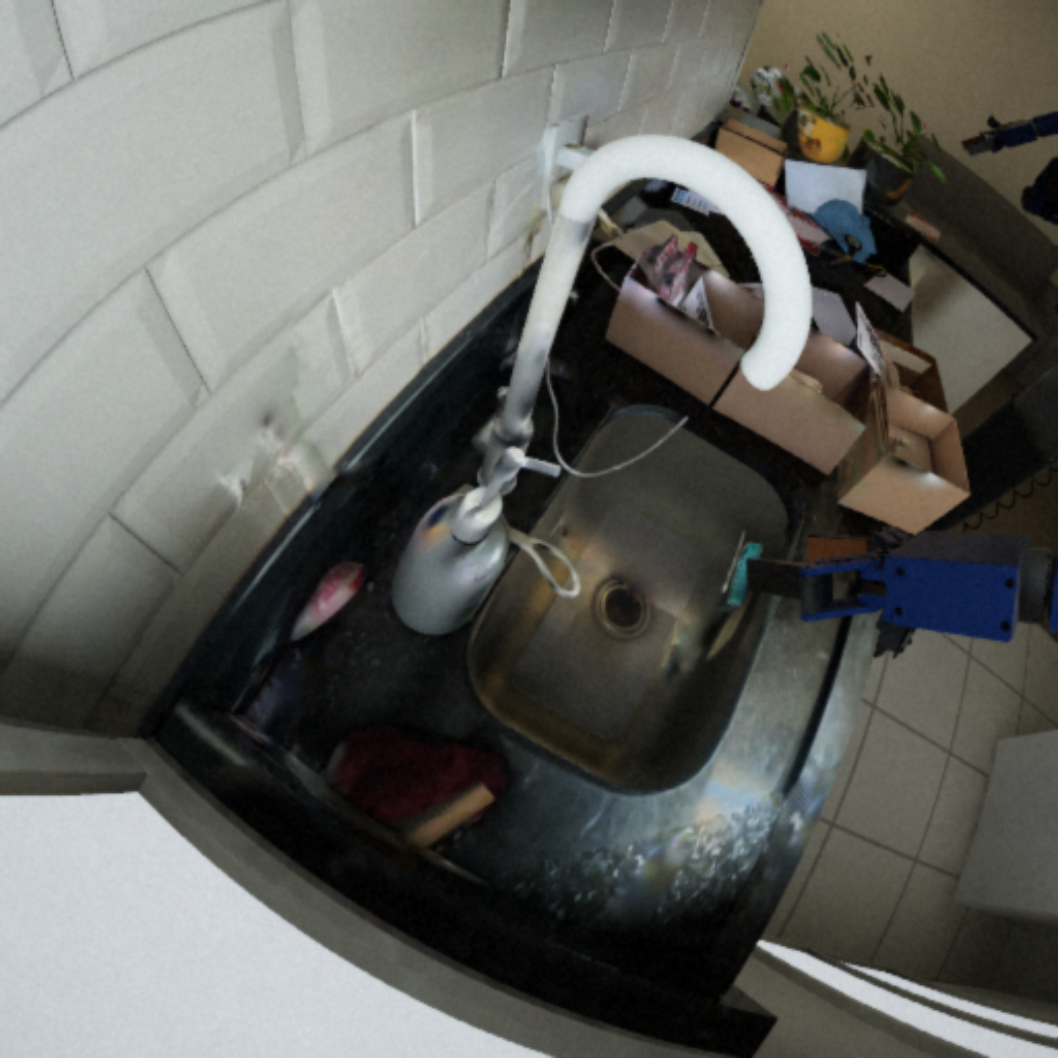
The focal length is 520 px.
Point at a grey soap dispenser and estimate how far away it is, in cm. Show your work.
Location: (437, 575)
Endpoints: (407, 545), (491, 587)
Size in the image = √((491 - 407)² + (587 - 545)²) = 94 px
Physical size ≈ 8.2 cm
Distance = focal length · physical size / size in the image = 520 · 8.2 / 94 = 45.4 cm
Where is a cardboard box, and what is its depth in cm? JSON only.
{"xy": [693, 370], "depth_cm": 62.6}
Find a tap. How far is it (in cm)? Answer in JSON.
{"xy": [511, 432], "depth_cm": 47.8}
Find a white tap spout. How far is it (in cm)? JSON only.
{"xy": [794, 310], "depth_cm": 22.5}
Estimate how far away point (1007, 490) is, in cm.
72.4
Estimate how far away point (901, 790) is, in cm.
128.3
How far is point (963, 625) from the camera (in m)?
0.20
